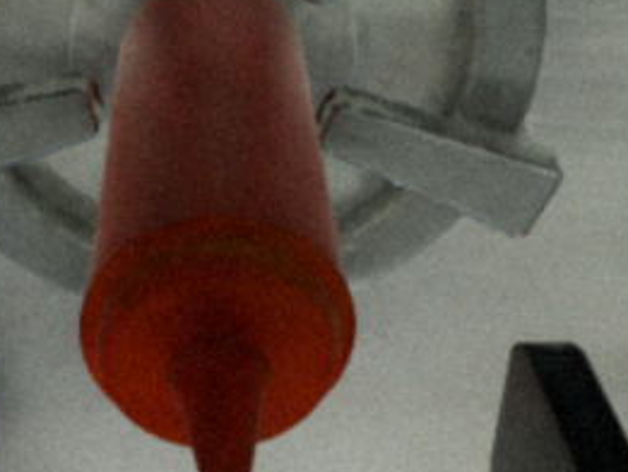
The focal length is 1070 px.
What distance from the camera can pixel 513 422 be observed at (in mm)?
118

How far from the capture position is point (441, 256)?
254 millimetres

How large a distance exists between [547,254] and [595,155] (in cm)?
2.7

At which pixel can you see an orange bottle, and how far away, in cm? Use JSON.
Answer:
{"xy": [196, 316], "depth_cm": 12.5}

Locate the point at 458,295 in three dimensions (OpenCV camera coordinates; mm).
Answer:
(34, 14, 261)

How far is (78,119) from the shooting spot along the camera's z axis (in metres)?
0.199

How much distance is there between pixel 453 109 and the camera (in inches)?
8.91

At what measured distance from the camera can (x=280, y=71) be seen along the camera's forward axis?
0.561 feet

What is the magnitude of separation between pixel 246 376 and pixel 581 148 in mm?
140

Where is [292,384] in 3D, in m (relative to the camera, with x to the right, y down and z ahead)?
(-0.003, 0.018, 0.132)

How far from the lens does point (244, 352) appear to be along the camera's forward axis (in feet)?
0.411

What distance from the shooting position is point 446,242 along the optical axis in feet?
0.828

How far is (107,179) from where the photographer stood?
0.499ft
